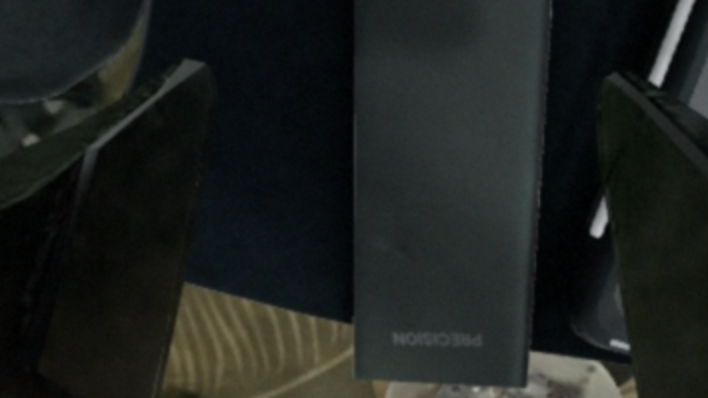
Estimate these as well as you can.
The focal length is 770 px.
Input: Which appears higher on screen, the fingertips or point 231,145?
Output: the fingertips
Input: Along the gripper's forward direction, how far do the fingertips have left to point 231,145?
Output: approximately 3.5 cm
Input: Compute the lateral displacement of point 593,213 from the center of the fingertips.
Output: 6.6 cm right
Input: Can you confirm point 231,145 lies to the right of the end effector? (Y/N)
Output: N
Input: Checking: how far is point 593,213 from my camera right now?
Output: approximately 24.2 cm
